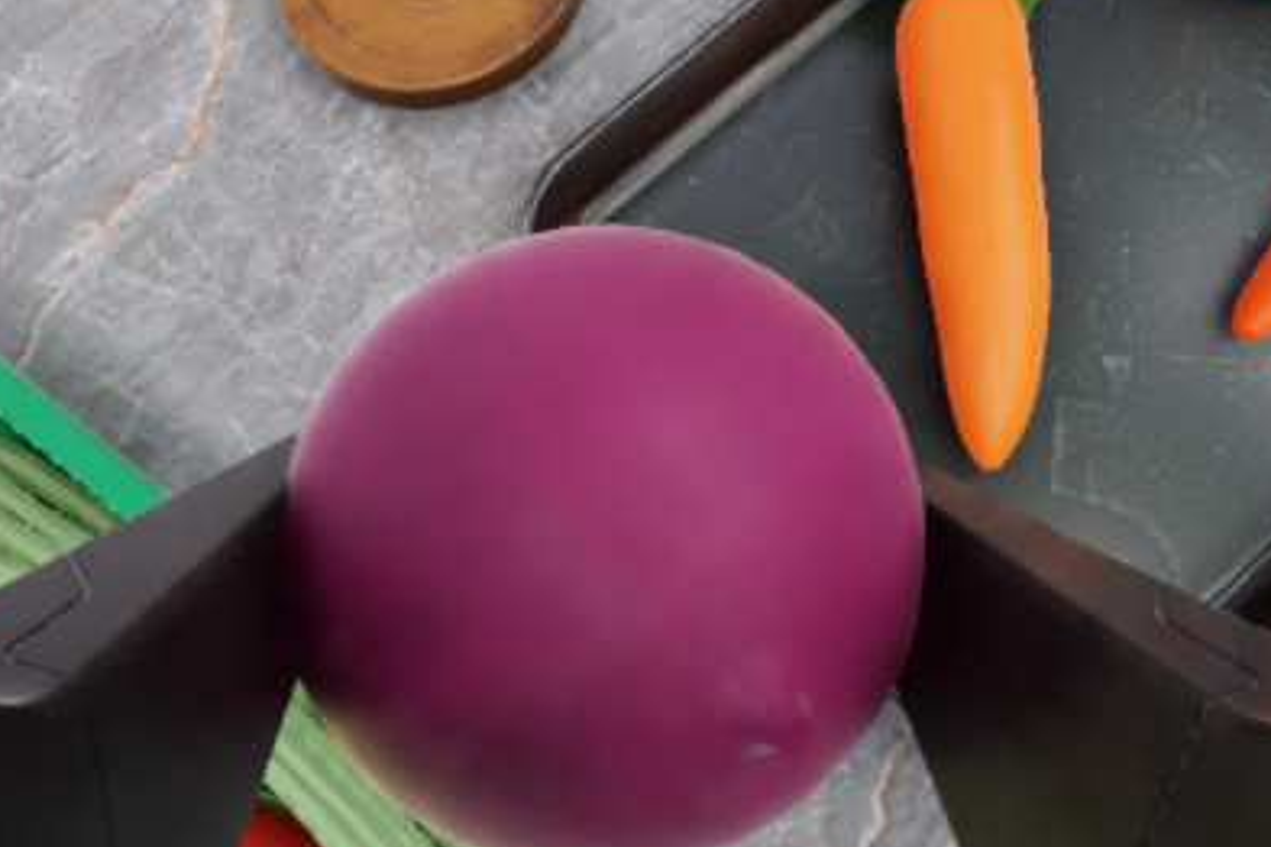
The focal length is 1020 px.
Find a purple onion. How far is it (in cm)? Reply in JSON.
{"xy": [693, 515], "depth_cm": 7.5}
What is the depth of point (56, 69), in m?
0.380
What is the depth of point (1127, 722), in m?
0.070
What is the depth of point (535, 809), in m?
0.081
